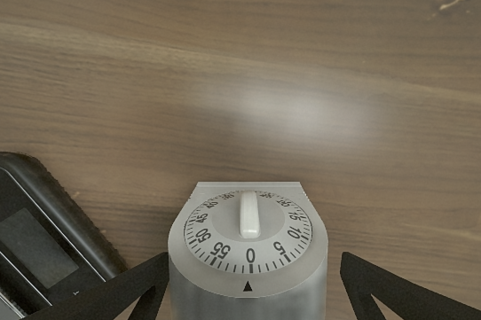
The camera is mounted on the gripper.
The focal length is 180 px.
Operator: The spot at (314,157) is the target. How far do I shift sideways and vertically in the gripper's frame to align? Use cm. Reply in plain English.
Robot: To center the spot at (314,157) on the tool axis, the gripper moves 4.6 cm right and 4.6 cm up.
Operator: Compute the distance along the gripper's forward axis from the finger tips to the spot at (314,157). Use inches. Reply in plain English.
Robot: Along the gripper's pointing direction, the spot at (314,157) lies ahead of the fingertips by 2.1 in.
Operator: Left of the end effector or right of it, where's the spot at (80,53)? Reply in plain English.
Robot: To center on the spot at (80,53), the arm must translate left.
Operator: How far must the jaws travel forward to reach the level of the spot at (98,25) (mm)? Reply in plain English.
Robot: The remaining forward travel before the fingers are even with the spot at (98,25) is 59 mm.
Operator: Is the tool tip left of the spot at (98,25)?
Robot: no
